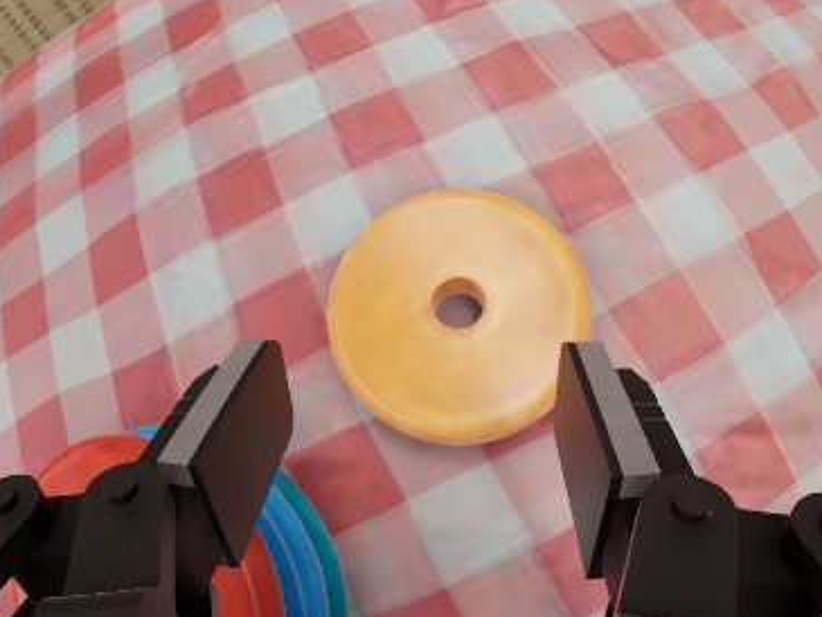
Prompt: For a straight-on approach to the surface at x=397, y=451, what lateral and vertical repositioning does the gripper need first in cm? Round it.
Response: left: 1 centimeter, down: 6 centimeters

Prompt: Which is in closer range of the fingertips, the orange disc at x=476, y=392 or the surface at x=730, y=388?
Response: the orange disc at x=476, y=392

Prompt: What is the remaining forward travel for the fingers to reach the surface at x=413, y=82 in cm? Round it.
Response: 16 centimeters

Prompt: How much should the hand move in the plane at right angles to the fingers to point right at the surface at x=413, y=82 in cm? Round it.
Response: left: 1 centimeter, up: 5 centimeters

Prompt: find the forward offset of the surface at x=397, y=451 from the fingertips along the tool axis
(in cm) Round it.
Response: 5 centimeters

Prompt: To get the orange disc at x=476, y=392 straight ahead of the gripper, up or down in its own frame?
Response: down

